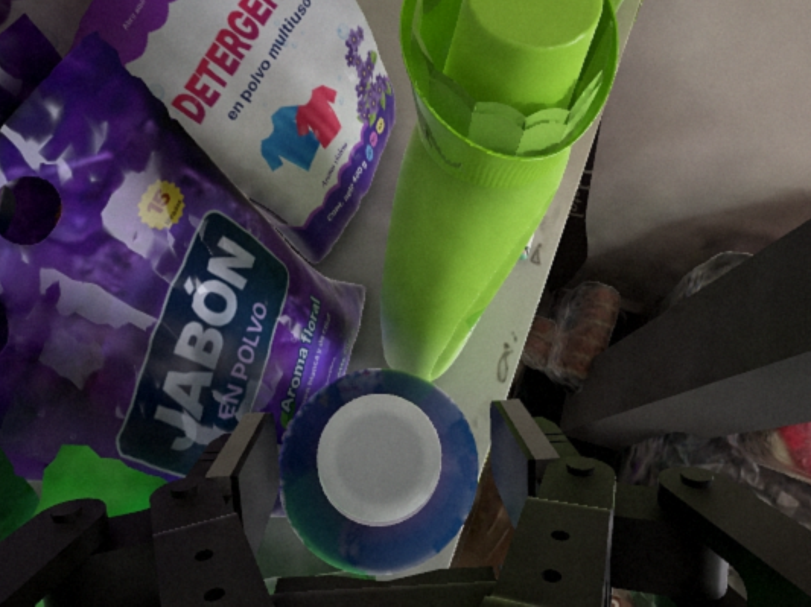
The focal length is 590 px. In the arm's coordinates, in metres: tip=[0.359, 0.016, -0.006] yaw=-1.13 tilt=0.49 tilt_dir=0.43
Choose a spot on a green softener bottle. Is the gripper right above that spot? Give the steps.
Green softener bottle: pixel (435, 289)
Where the gripper would land: (384, 449)
Offset right in the image ≈ 0.024 m
Offset up in the image ≈ 0.064 m
Image right, in the arm's axes = (cos(yaw), sin(yaw)) = (cos(-1.13), sin(-1.13)) = (0.427, -0.904)
Image up, in the arm's axes = (-sin(yaw), cos(yaw)) = (0.904, 0.427)
Move = offset right · image right + offset up · image up = 0.024 · (0.427, -0.904) + 0.064 · (0.904, 0.427) = (0.068, 0.006) m
Goal = tip + move = (0.359, 0.016) + (0.068, 0.006) = (0.427, 0.022) m
Length of the move = √(0.068² + 0.006²) = 0.068 m
Lined up (within 0.02 m)? 0.068 ≥ 0.02, so no
